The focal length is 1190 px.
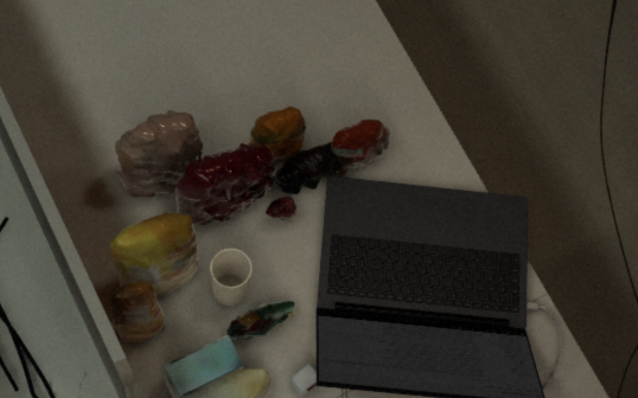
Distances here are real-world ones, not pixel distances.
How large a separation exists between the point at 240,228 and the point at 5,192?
1.300 ft

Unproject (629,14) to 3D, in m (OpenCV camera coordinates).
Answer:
(0.809, -0.481, 3.116)

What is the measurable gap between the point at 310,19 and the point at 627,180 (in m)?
1.136

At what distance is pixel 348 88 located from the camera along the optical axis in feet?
6.955

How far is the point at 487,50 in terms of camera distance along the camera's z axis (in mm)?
3037

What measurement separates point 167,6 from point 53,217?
2.131 feet

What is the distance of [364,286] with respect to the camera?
6.476 feet

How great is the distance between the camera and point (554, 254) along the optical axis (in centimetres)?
285.2

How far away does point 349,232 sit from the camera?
2006 millimetres

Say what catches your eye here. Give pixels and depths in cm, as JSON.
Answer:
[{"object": "laptop", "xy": [388, 312], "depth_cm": 195.7}, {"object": "white bag", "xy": [257, 387], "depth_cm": 184.8}, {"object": "red snack bag", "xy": [203, 192], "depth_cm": 184.9}, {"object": "yellow snack bag", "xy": [163, 261], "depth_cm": 178.5}]

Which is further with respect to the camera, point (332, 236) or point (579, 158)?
point (579, 158)

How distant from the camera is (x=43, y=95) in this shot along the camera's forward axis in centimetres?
205.9

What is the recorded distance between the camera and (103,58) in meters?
2.096

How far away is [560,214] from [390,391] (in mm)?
1238

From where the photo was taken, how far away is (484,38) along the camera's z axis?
304.9cm

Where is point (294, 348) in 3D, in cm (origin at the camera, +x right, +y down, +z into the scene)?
(-4.0, 24.4, 193.9)

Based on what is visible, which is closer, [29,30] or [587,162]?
[29,30]

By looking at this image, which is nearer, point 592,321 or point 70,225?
point 70,225
